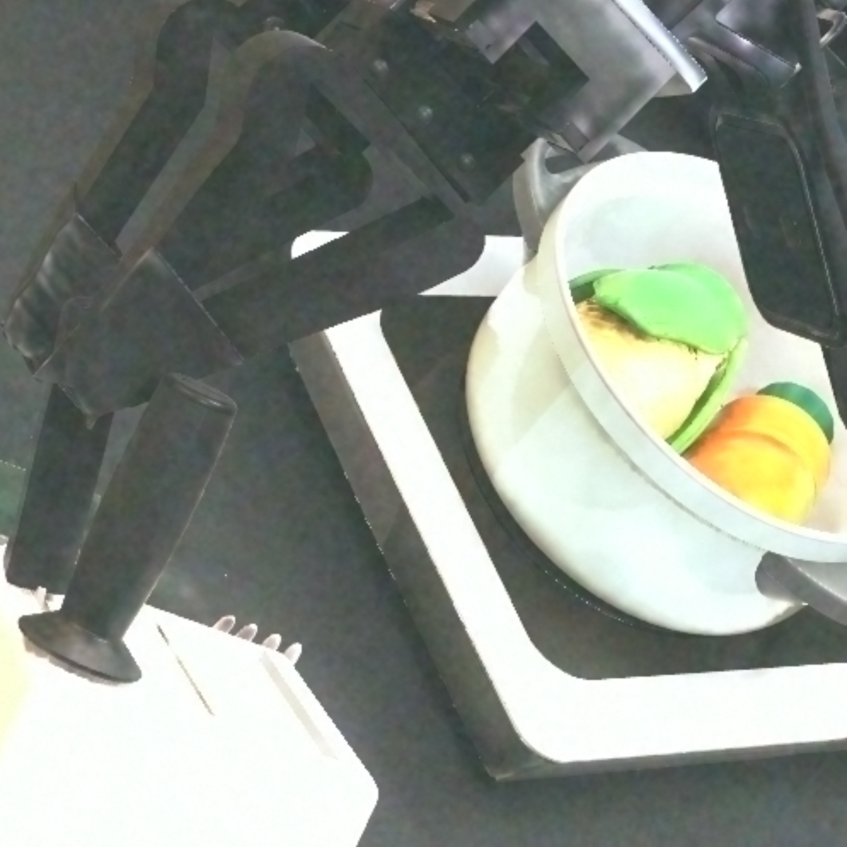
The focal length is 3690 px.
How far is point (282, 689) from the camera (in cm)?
70.9
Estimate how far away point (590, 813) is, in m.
0.898
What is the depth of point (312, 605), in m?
0.893
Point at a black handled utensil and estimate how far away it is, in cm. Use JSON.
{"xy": [174, 430], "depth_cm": 65.0}
